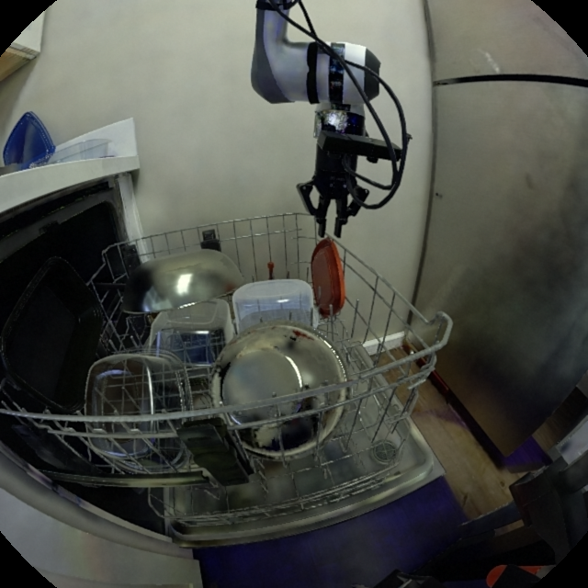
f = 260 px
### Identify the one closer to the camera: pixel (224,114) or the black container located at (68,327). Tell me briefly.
Closer: the black container located at (68,327)

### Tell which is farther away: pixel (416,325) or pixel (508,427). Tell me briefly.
Looks like pixel (416,325).

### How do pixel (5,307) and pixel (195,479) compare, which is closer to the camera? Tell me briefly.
It's pixel (195,479).

